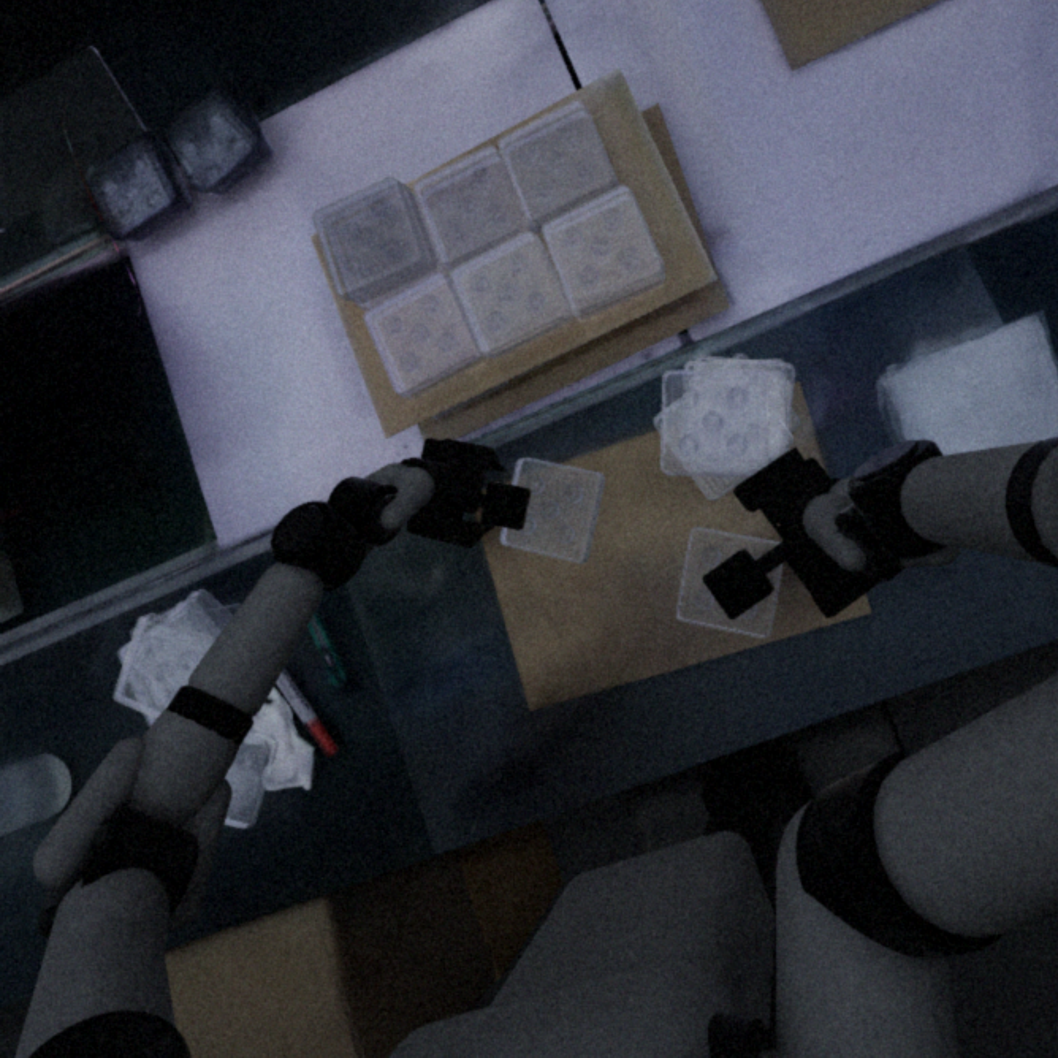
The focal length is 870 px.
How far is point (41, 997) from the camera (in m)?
0.47
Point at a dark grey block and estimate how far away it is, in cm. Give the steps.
Location: (137, 189)
Opposite edges: (99, 213), (177, 164)
Size in the image = √((177 − 99)² + (213 − 164)²) = 92 px
True size ≈ 11.3 cm
Depth = focal length × true size ÷ size in the image = 870 × 11.3 ÷ 92 = 106.9 cm
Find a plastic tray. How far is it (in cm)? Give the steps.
Location: (726, 437)
Opposite edges: (715, 369), (715, 476)
Size in the image = 476 − 369 = 107 px
True size ≈ 10.3 cm
Depth = focal length × true size ÷ size in the image = 870 × 10.3 ÷ 107 = 83.7 cm
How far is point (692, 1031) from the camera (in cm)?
39.3
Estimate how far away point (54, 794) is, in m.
1.06
